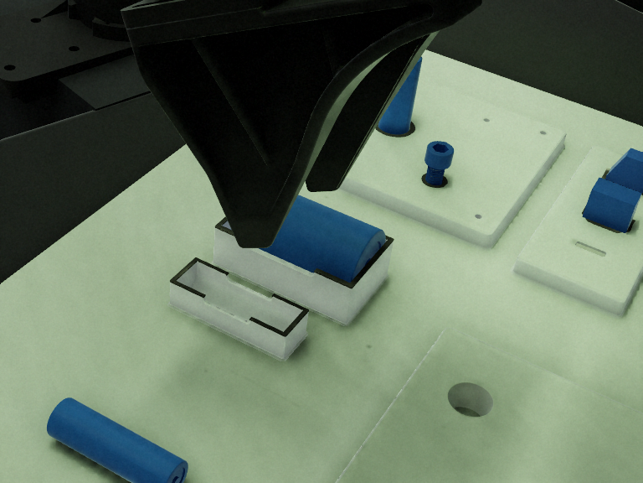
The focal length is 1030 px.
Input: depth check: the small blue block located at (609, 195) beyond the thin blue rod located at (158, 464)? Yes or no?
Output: yes
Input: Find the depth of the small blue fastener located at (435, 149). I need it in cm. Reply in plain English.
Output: 48.9 centimeters from the camera.
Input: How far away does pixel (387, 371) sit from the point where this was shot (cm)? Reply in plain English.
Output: Looks like 40.4 centimeters.
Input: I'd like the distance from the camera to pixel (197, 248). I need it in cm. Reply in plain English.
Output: Close to 45.0 centimeters.
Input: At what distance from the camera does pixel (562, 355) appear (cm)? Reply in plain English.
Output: Around 42.2 centimeters.
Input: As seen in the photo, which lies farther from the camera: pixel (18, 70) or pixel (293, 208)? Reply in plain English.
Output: Pixel (18, 70) is the farther one.
